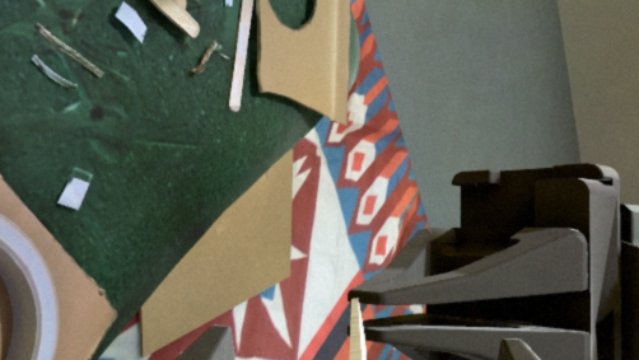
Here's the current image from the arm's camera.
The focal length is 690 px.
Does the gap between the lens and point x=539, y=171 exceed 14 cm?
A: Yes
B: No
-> A: Yes
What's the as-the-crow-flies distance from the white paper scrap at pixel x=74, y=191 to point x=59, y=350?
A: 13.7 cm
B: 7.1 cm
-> B: 7.1 cm
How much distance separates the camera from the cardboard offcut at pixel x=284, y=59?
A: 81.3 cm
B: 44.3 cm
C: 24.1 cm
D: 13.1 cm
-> B: 44.3 cm
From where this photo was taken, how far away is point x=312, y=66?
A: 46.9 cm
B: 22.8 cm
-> A: 46.9 cm
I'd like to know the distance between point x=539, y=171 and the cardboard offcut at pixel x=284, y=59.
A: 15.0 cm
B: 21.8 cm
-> B: 21.8 cm
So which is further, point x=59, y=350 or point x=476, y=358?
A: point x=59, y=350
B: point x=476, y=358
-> A: point x=59, y=350
